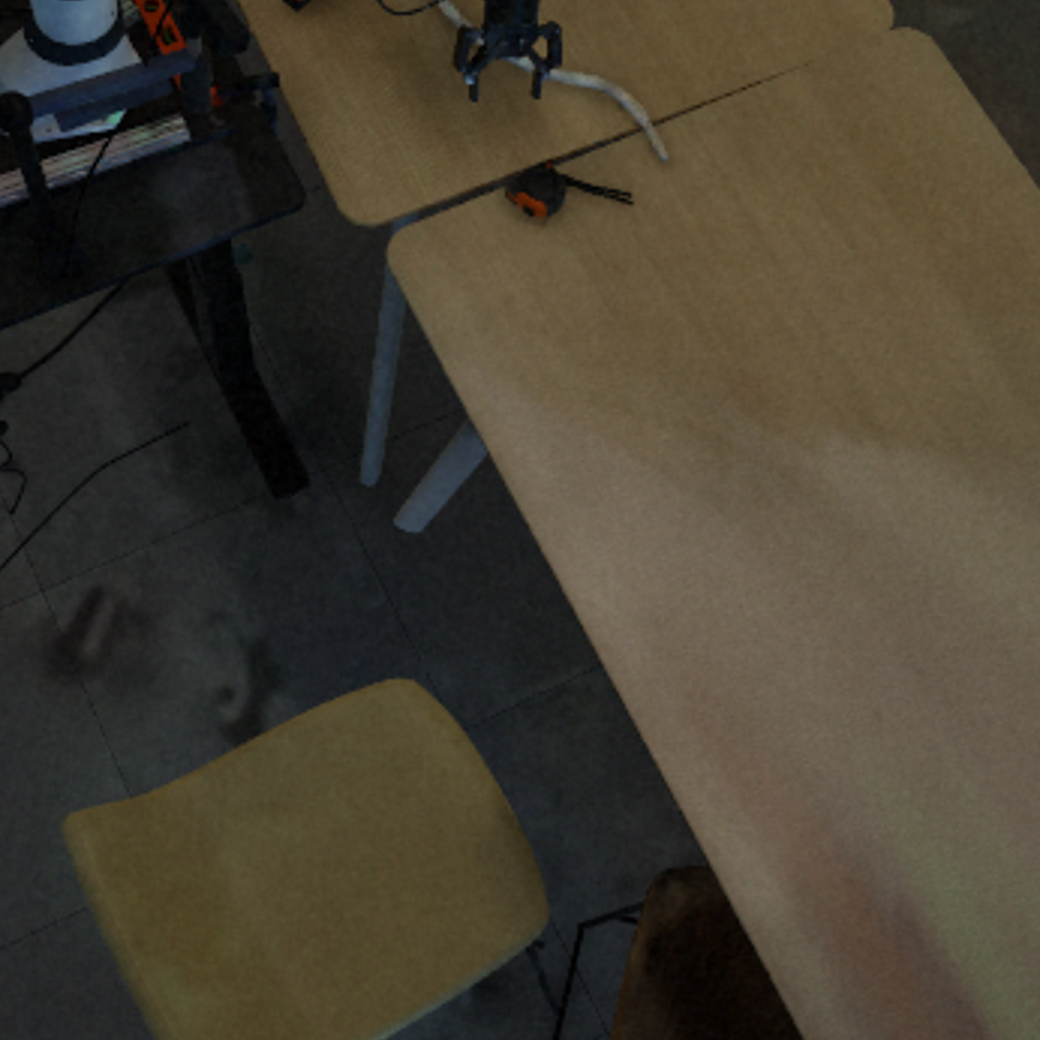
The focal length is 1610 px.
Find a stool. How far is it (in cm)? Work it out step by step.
Pixel: (308, 954)
Endpoints: (251, 739), (379, 1039)
Size in the image = √((379 − 251)² + (1039 − 739)²) = 326 px
Actual size ≈ 44.1 cm
Depth = focal length × actual size / size in the image = 1610 × 44.1 / 326 = 217.8 cm
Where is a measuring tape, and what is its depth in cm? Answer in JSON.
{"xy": [533, 181], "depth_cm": 227.7}
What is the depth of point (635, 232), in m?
2.291
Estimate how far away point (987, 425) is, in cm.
219.6
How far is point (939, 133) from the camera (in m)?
2.361
